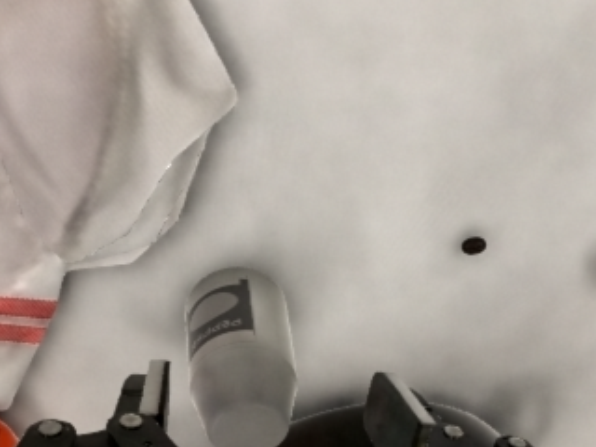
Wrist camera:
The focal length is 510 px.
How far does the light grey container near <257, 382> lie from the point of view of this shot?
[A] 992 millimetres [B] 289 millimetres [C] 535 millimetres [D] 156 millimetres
[D] 156 millimetres
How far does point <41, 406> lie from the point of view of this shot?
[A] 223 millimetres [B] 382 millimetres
[A] 223 millimetres
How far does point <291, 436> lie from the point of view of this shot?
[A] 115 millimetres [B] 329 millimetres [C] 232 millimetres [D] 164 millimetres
[C] 232 millimetres
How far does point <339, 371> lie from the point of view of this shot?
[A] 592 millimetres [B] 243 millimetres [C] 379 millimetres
[B] 243 millimetres
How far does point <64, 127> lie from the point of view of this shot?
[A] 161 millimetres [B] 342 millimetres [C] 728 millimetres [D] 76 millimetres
[A] 161 millimetres
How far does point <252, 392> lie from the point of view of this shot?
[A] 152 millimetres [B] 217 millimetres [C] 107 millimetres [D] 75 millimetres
[A] 152 millimetres
